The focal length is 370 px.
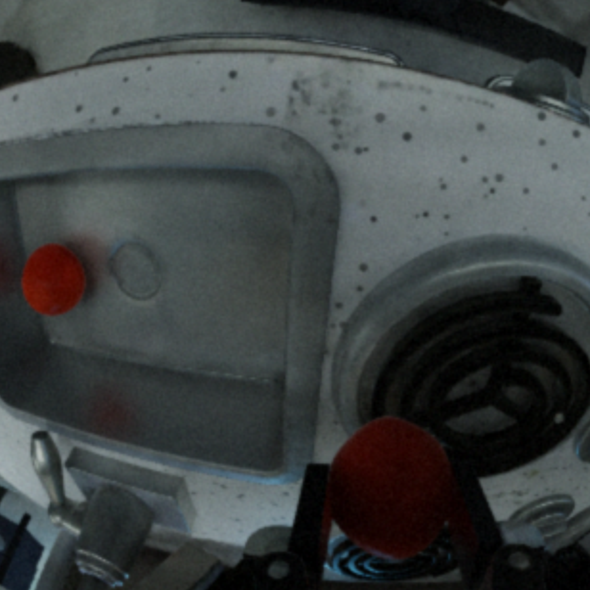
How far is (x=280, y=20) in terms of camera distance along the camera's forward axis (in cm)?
53.9

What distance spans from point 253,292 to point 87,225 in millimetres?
119

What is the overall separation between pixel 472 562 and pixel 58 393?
271mm

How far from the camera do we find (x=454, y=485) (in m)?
0.089

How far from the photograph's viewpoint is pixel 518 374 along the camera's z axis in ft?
0.396

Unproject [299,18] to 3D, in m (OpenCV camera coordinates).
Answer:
(-0.018, -0.487, 0.533)

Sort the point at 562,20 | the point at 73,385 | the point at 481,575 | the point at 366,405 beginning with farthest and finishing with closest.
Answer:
the point at 562,20 > the point at 73,385 > the point at 366,405 > the point at 481,575

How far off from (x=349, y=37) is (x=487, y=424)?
642 millimetres

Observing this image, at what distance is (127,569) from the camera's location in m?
0.170

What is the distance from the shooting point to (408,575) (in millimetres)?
220

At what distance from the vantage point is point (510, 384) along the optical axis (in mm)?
121

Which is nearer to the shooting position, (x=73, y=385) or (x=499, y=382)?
(x=499, y=382)

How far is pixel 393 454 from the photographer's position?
0.089 metres

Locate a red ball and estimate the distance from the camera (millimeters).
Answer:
(50,290), 199 millimeters

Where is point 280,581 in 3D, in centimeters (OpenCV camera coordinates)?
(-0.6, 5.6, 5.9)

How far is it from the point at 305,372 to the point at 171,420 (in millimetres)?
116

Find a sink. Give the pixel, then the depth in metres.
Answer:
(215, 297), 0.222 metres

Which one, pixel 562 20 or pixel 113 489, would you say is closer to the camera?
pixel 113 489

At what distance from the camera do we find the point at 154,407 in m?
0.226
